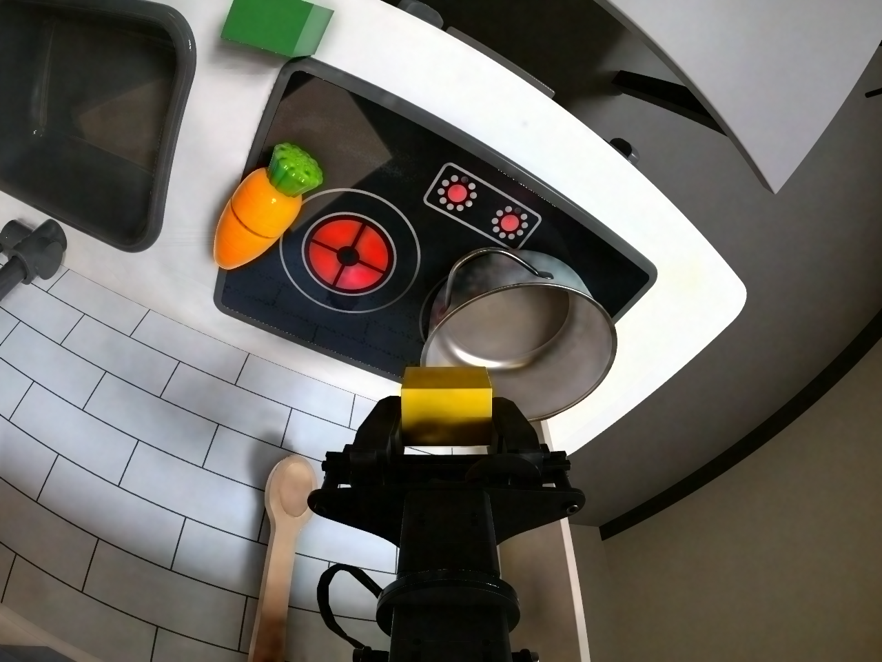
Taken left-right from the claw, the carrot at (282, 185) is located 0.081 meters left.
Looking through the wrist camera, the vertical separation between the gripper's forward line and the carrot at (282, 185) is 0.112 meters up.
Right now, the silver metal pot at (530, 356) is 0.129 meters from the gripper tips.
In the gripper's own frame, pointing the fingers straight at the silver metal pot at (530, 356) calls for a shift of 0.067 meters right and 0.014 meters down.
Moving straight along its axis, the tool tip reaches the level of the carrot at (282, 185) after 0.022 meters.
